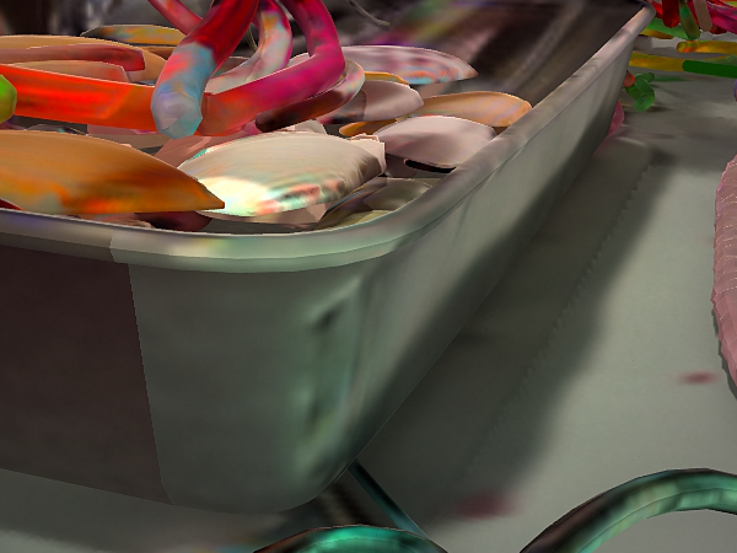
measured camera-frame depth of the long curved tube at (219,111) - 25cm
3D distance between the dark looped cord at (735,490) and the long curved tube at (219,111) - 15cm
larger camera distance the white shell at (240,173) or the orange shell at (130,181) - the white shell
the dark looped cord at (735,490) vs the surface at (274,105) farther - the surface at (274,105)
